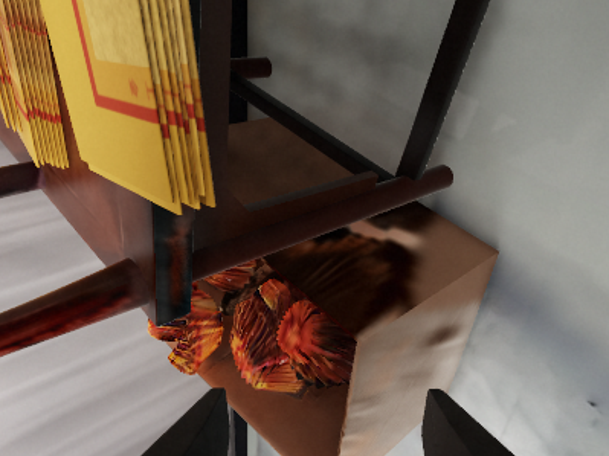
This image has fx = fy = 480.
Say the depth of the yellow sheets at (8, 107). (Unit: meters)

That's 0.419 meters.

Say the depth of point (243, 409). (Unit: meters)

That's 0.752 meters.

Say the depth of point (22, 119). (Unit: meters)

That's 0.418 meters.

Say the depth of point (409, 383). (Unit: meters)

That's 0.626 meters.

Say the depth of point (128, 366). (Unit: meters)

That's 1.042 meters.

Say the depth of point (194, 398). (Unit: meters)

That's 1.232 meters.

